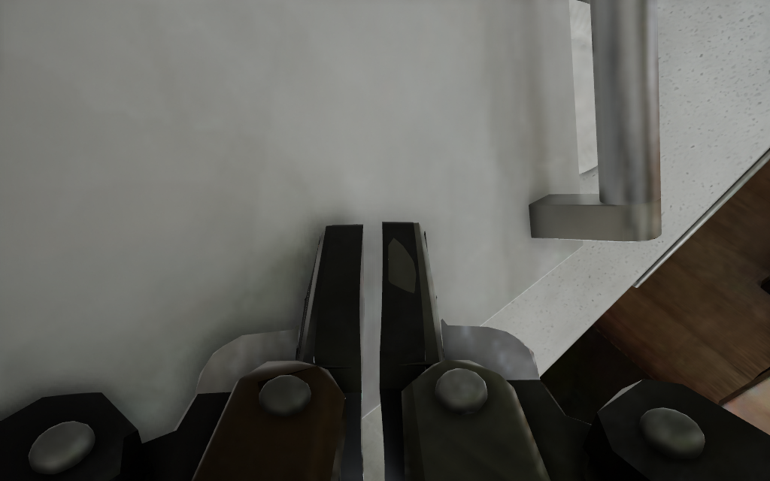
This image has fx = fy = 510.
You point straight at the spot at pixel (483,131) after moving 3cm to the right and 1cm up.
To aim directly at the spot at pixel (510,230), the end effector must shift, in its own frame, down.
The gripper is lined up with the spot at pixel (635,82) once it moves 7cm to the right and 2cm up.
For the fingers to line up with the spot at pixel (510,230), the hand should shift 4cm to the right.
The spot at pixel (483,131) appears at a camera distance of 14cm.
